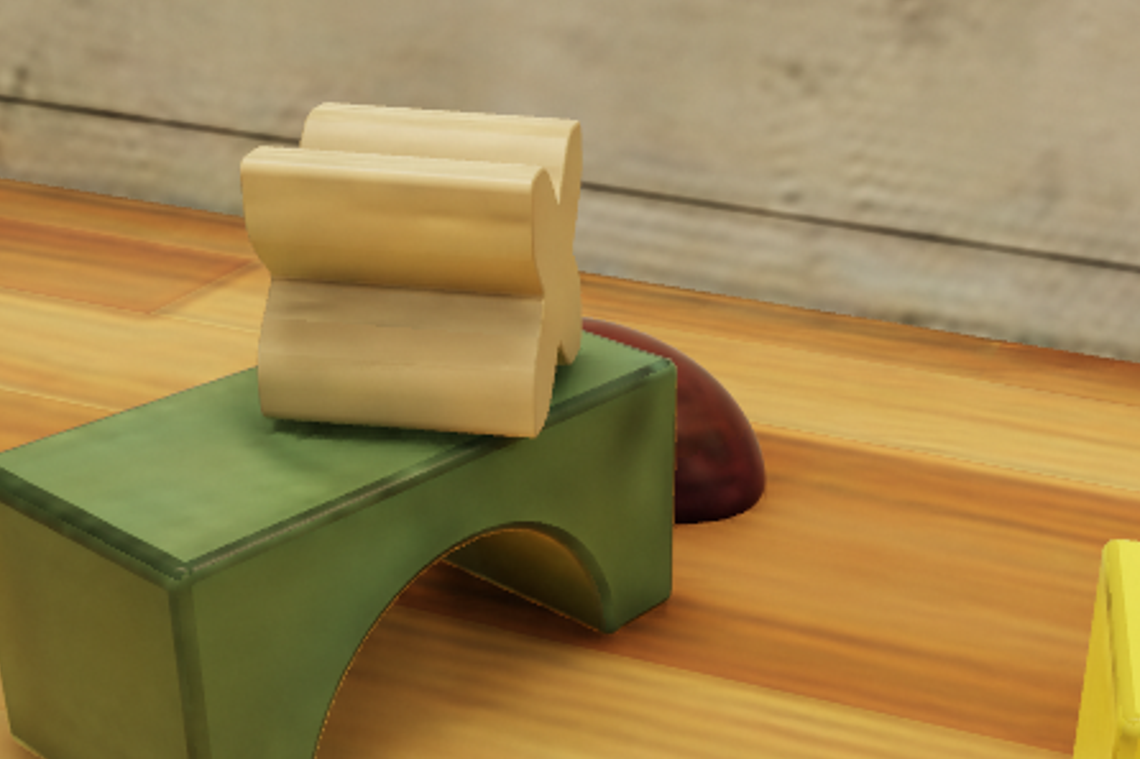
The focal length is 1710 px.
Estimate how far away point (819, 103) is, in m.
0.260
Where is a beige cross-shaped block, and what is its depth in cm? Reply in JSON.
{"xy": [425, 256], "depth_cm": 14.7}
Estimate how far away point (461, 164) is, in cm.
14.5
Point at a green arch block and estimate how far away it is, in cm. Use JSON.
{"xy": [272, 560], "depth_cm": 13.7}
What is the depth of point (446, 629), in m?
0.179
